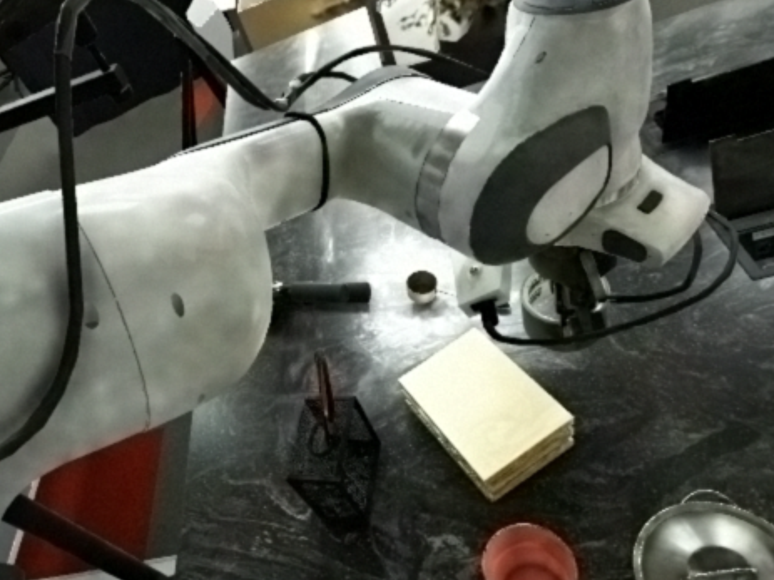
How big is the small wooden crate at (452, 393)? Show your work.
True size ≈ 16.5 cm
Edge pixels: (439, 351), (539, 469)
Size in pixels = √((539 - 439)² + (469 - 351)²) = 155 px
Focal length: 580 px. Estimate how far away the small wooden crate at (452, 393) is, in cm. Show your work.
Depth = focal length · true size / size in pixels = 580 · 16.5 / 155 = 61.7 cm
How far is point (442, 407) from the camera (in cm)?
63.0
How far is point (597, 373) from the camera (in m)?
0.655
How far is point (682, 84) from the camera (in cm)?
77.1
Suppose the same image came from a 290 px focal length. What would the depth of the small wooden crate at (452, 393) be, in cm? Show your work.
Depth = focal length · true size / size in pixels = 290 · 16.5 / 155 = 30.9 cm
